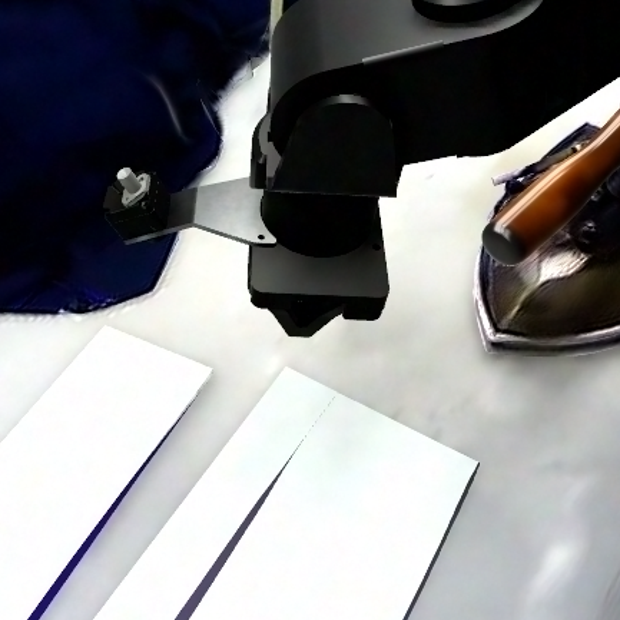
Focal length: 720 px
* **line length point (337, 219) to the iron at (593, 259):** 24 cm
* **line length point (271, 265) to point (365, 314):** 5 cm
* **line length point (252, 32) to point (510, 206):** 40 cm
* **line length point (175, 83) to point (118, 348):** 25 cm
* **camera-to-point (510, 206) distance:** 42 cm
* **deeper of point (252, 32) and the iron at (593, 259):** Point (252, 32)
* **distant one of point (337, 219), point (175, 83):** Point (175, 83)
